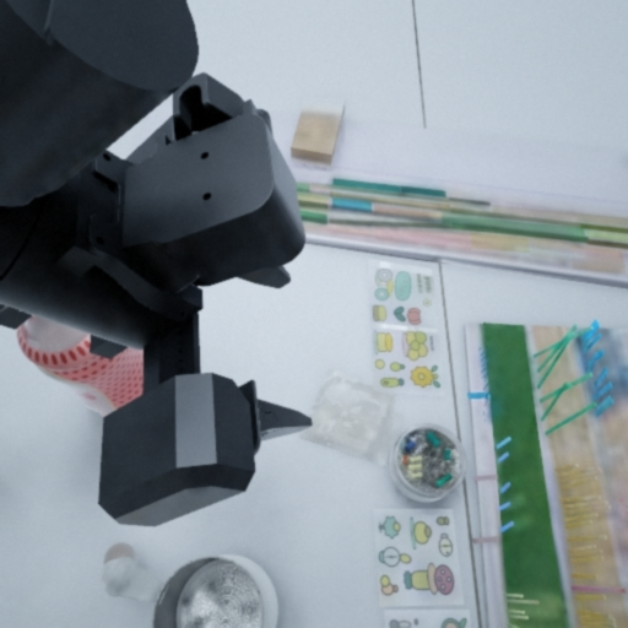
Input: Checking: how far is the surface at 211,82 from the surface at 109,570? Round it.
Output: 0.31 meters
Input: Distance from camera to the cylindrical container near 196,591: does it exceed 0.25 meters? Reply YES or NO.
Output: YES
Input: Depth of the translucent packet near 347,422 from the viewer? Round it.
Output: Somewhere near 0.50 meters.
